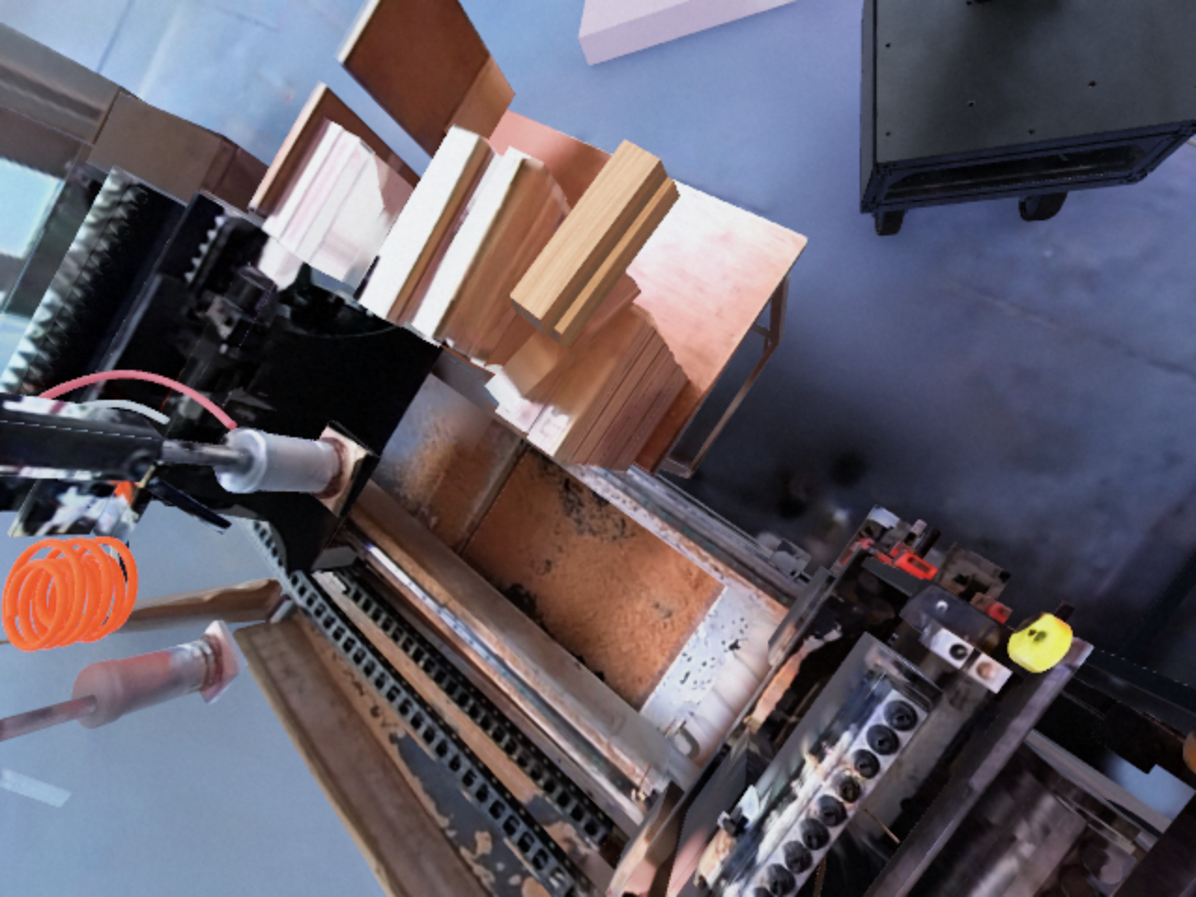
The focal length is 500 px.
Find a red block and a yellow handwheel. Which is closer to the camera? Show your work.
Red block: at (911, 555), depth ≈ 75.8 cm
Yellow handwheel: at (1047, 641), depth ≈ 40.3 cm
Compare the depths: 40.3 < 75.8
Answer: yellow handwheel
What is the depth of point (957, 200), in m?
1.113
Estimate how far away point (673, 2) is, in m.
1.524
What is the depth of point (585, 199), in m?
0.452
